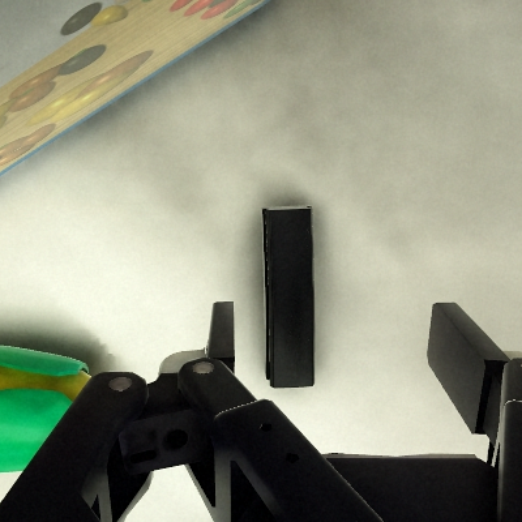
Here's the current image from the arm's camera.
Q: Estimate how far the small black block at pixel <290, 311> sits to the left or right of the gripper tips.
A: Left: 0.9 cm.
Q: Point <445, 200>: left or right of the hand?
A: Right.
Q: What distance along the pointing axis separates the jaws from point <445, 200>?
A: 5.0 cm.
